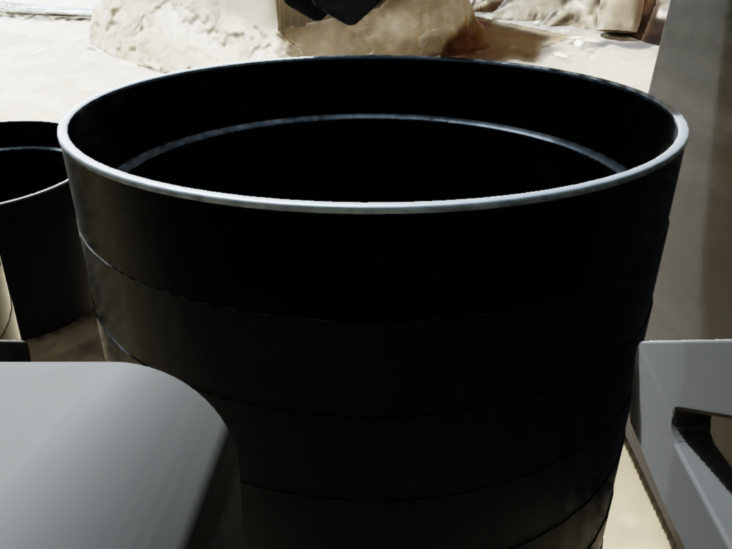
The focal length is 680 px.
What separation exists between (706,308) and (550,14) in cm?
104.8

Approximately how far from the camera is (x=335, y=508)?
0.130 metres

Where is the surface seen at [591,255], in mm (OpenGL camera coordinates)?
(39, 3, -119)

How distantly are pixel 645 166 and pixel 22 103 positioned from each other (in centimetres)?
86.7

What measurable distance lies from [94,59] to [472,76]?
907 mm

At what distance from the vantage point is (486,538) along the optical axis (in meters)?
0.139

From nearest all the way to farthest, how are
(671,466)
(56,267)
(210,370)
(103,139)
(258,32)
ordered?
(671,466), (210,370), (103,139), (56,267), (258,32)

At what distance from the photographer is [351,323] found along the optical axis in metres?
0.112

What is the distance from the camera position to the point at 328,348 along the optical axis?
115 millimetres

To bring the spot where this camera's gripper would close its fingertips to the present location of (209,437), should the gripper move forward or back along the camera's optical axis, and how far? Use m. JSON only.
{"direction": "back", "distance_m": 0.082}

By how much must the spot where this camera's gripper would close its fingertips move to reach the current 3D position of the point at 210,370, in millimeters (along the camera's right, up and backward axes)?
(-23, 0, -10)

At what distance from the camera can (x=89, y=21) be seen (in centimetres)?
117.5

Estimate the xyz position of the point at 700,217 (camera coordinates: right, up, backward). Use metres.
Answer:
(0.132, 0.023, -0.269)

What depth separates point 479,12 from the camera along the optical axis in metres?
1.260

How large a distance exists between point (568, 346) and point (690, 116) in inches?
7.62

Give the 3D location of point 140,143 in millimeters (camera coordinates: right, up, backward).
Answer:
(-64, 37, -194)

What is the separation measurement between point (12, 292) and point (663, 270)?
0.368 m

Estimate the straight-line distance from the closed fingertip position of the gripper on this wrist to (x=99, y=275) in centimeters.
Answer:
5.7

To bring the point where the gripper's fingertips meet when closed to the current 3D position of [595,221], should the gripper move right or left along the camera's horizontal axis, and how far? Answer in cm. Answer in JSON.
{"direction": "right", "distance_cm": 4.4}

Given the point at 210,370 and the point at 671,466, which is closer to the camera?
the point at 671,466

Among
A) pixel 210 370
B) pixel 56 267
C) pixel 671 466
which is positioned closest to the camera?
pixel 671 466

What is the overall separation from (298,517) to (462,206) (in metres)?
0.070

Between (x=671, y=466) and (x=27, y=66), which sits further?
(x=27, y=66)

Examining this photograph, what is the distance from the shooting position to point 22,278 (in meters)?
0.417

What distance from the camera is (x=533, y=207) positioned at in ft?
0.355

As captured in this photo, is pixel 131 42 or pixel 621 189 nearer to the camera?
pixel 621 189

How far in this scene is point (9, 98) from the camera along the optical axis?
2.757 ft
